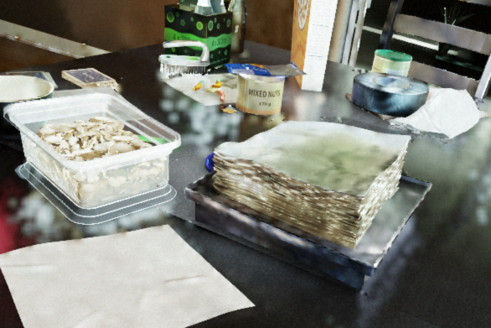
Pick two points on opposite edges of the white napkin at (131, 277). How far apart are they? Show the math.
Actual size ~ 16.2 cm
Opposite edges: (21, 318), (198, 254)
Size in the image = sqrt((198 - 21)**2 + (318 - 254)**2) = 188 px
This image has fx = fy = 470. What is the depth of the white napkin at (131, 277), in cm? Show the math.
Distance = focal length * actual size / size in the image = 470 * 16.2 / 188 = 40.5 cm
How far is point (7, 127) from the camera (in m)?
0.610
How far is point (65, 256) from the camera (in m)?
0.447
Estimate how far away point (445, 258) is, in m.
0.531
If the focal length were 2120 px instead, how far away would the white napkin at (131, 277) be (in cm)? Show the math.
Distance = focal length * actual size / size in the image = 2120 * 16.2 / 188 = 182.7 cm
